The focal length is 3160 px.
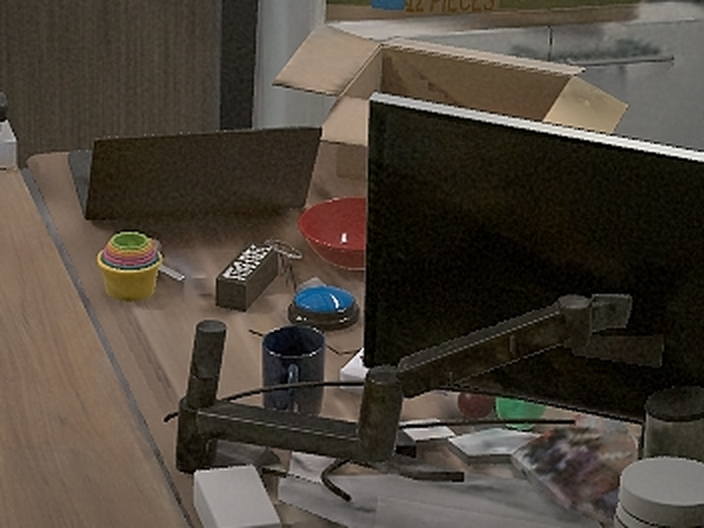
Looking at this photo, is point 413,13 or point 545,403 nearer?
point 545,403

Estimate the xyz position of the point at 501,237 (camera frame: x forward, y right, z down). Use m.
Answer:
(3.623, 0.170, -0.031)

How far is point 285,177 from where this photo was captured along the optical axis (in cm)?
441.1

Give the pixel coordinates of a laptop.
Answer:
[243, 171]

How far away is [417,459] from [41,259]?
668 millimetres

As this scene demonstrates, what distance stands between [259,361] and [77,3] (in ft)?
5.85

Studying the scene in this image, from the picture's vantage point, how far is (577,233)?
3585mm

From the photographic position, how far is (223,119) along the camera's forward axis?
6.00m

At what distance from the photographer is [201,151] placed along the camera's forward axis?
4.32 m

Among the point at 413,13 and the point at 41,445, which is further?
the point at 413,13

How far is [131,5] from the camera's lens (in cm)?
572.9

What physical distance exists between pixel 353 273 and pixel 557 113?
0.42 meters

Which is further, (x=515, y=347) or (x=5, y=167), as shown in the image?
(x=5, y=167)

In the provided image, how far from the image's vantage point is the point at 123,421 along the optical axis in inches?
150.52

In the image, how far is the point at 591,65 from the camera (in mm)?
5565

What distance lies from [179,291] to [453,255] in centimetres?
68.2

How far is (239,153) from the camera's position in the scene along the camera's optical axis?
4.33 meters

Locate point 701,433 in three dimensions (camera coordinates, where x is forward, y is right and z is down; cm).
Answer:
(355.8, 39.1, 19.0)
